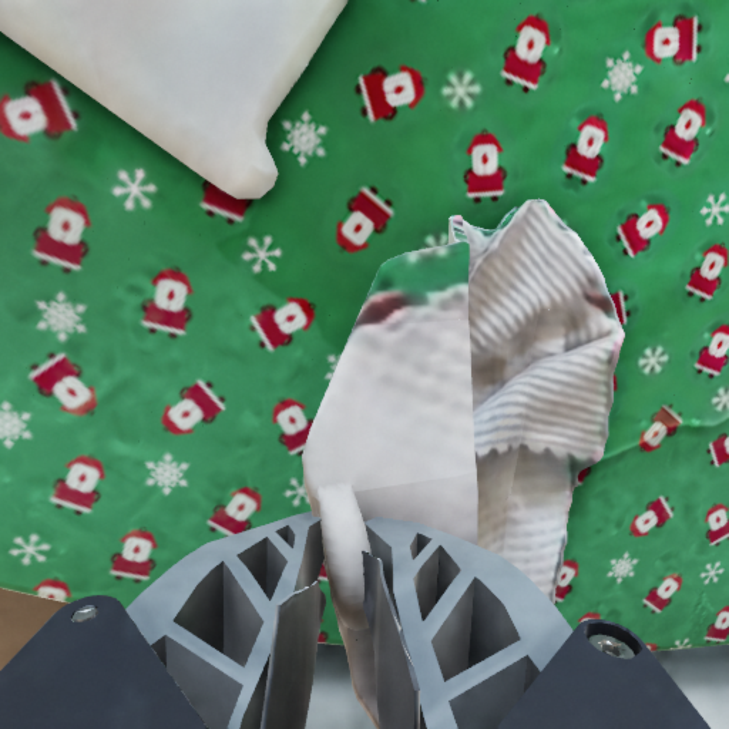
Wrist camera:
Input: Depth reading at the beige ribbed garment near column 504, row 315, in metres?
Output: 0.164
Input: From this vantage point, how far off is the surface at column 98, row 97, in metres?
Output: 0.139
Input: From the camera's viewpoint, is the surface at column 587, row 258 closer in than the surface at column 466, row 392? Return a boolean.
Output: false
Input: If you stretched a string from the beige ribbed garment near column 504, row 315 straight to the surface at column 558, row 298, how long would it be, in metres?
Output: 0.026
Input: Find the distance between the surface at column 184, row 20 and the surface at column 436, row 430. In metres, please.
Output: 0.132
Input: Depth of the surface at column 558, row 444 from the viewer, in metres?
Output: 0.190
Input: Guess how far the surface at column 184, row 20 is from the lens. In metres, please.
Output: 0.136
